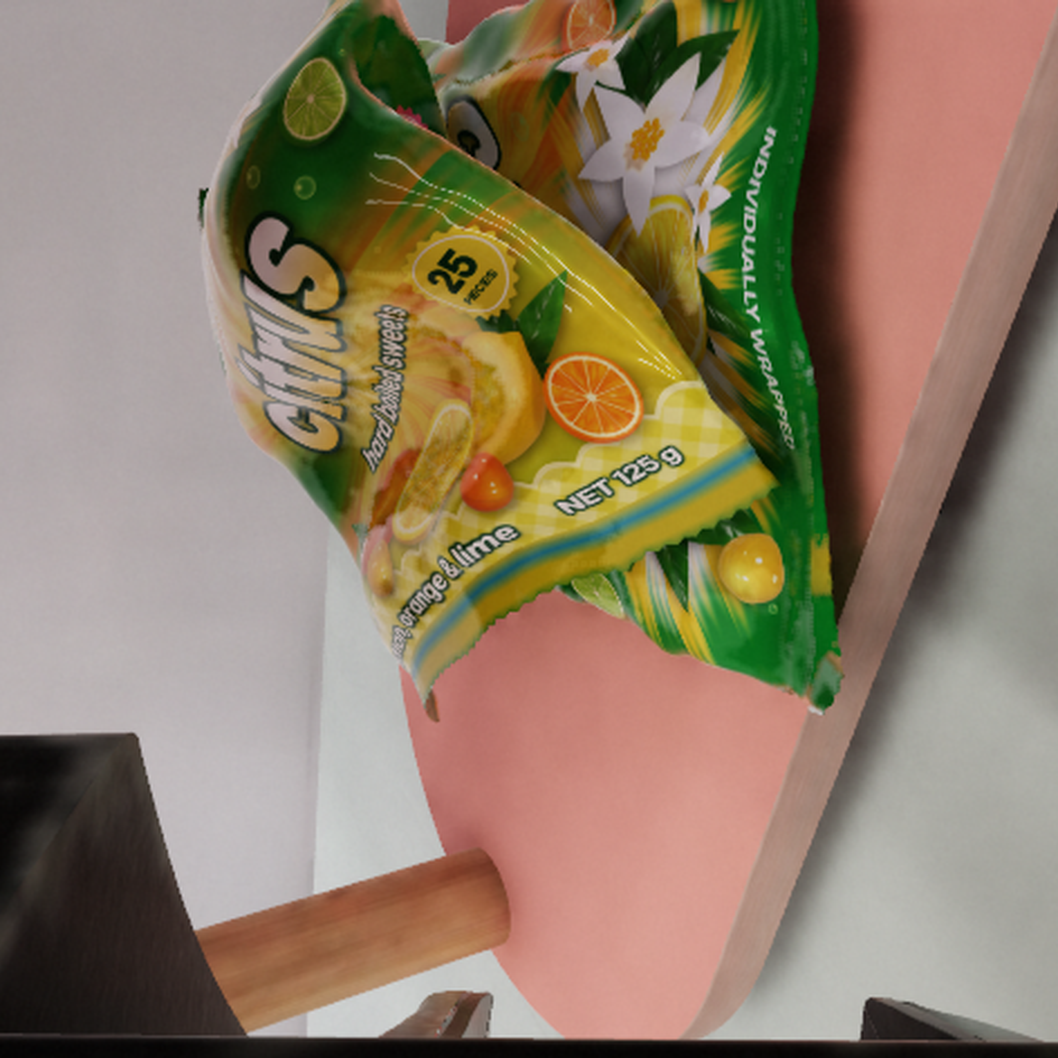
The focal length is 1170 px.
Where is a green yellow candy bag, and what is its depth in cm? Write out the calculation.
Location: (370, 337)
Edges: (253, 92), (588, 577)
Size in the image = sqrt((588 - 253)^2 + (577 - 92)^2) = 589 px
Actual size: about 10.0 cm
Distance = focal length * actual size / size in the image = 1170 * 10.0 / 589 = 19.9 cm
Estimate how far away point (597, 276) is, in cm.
18.0
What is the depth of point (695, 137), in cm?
19.1
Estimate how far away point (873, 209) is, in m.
0.178
